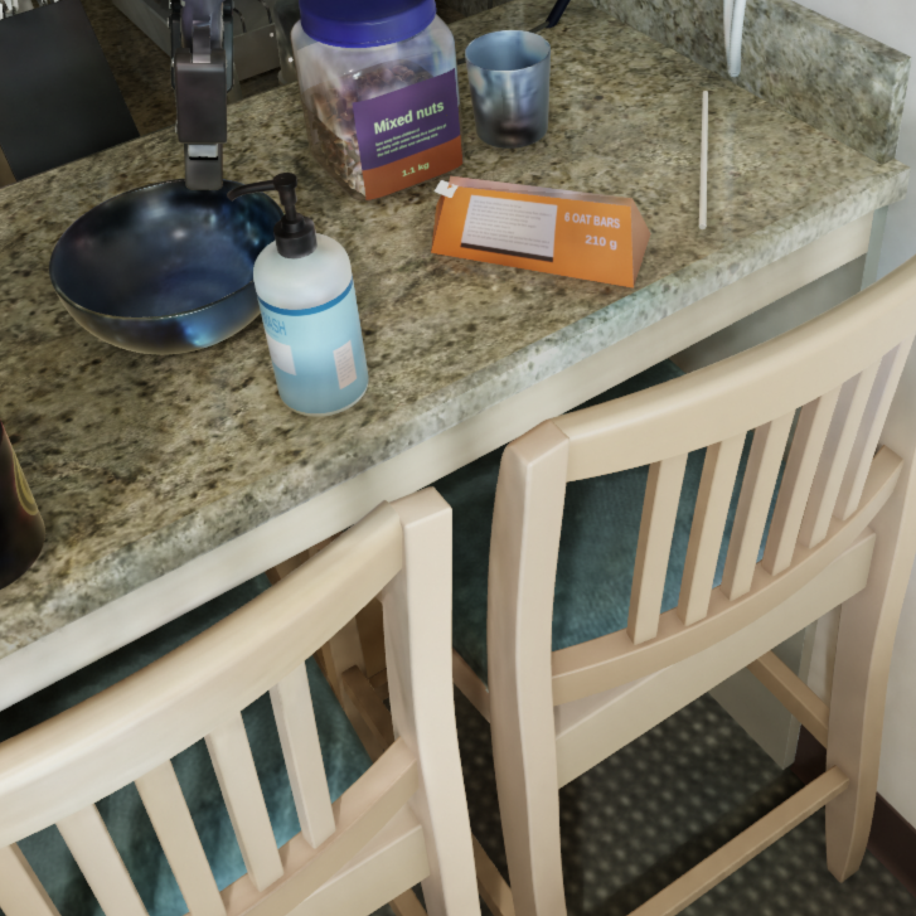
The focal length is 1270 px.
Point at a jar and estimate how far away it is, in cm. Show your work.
Location: (392, 119)
Edge pixels: (303, 112), (459, 99)
Size in the image = √((459 − 303)² + (112 − 99)²) = 157 px
Real size ≈ 14.2 cm
Distance = focal length × real size / size in the image = 1270 × 14.2 / 157 = 114.9 cm
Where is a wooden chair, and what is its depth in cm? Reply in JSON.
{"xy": [562, 566], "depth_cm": 121.1}
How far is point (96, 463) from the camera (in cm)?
89.3
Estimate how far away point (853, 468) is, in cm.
106.5
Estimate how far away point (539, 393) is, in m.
1.002
